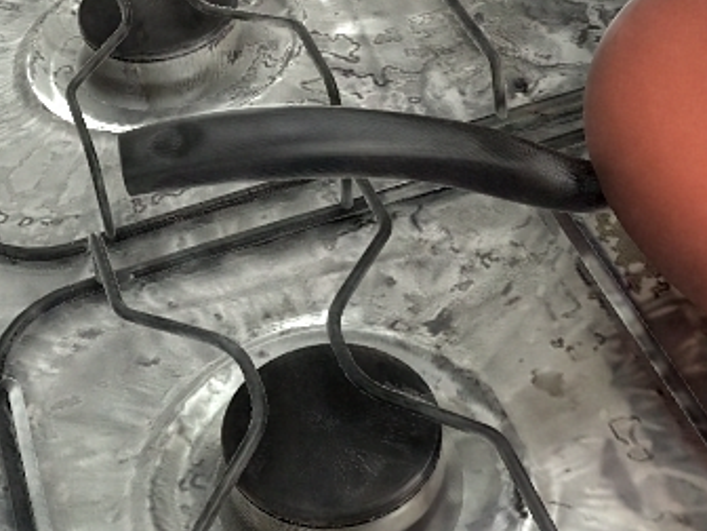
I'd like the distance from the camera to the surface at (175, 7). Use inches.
25.0 inches.

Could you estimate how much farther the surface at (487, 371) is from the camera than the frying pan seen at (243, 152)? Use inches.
3.4 inches.

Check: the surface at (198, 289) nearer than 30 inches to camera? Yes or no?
Yes.

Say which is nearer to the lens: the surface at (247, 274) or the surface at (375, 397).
The surface at (375, 397).

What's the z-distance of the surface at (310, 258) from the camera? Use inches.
22.2 inches.

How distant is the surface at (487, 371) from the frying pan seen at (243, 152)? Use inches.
5.3 inches.

